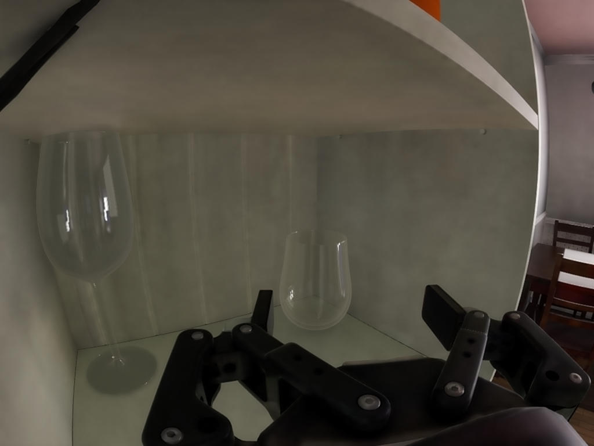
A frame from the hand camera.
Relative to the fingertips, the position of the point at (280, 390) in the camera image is lower.
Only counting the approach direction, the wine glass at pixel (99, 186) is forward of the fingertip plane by 1.2 in.
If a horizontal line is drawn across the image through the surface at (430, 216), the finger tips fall below it.
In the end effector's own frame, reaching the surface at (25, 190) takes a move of 10.2 in left, 2.6 in up and 0.9 in forward.
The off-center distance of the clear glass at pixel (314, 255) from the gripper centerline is 0.4 in left.
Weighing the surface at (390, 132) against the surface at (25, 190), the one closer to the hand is the surface at (390, 132).
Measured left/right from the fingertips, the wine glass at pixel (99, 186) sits 6.9 in left.
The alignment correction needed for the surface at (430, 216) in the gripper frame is 4.0 in right and 1.0 in up.
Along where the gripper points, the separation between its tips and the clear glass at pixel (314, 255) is 5.5 in.
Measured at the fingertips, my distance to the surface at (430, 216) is 5.8 in.
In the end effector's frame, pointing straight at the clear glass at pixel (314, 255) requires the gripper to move down.
